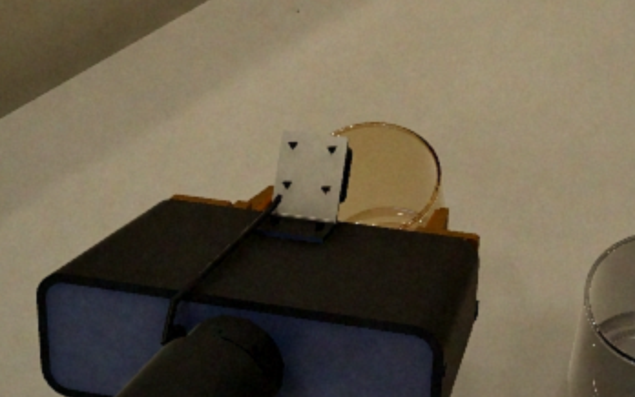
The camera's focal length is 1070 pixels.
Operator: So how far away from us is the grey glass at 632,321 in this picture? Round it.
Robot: Approx. 0.53 m
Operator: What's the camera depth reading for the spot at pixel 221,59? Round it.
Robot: Approx. 0.70 m
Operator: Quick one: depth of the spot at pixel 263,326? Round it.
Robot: Approx. 0.36 m
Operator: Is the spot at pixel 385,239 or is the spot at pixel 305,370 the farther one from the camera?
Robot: The spot at pixel 385,239
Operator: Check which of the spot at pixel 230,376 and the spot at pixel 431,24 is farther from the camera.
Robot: The spot at pixel 431,24
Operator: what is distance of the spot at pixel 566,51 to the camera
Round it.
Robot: Approx. 0.66 m
